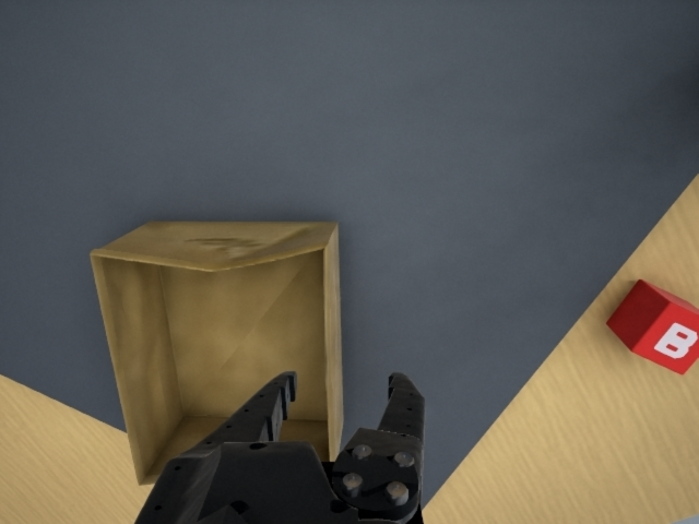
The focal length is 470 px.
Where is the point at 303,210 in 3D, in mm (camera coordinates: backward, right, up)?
(-242, -24, 27)

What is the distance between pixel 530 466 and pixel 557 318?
4.08 inches

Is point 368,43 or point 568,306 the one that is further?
point 568,306

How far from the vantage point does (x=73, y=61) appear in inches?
8.88

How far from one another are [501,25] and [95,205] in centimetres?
22.0

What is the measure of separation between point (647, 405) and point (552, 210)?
0.438ft

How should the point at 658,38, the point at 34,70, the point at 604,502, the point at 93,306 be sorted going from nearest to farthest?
1. the point at 658,38
2. the point at 34,70
3. the point at 93,306
4. the point at 604,502

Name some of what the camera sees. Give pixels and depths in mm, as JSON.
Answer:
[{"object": "red cube", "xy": [676, 333], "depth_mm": 218}]

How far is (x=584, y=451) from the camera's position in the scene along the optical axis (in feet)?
0.92

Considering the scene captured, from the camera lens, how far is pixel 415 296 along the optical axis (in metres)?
0.25

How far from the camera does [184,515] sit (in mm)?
101

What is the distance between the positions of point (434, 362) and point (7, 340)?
258 mm

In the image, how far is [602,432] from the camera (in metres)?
0.28

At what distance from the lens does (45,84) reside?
0.23 m

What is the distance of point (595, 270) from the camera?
239mm

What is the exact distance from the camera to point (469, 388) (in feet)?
0.89

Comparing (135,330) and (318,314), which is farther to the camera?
(318,314)

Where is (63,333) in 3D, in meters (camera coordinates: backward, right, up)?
(-0.281, -0.171, -0.043)
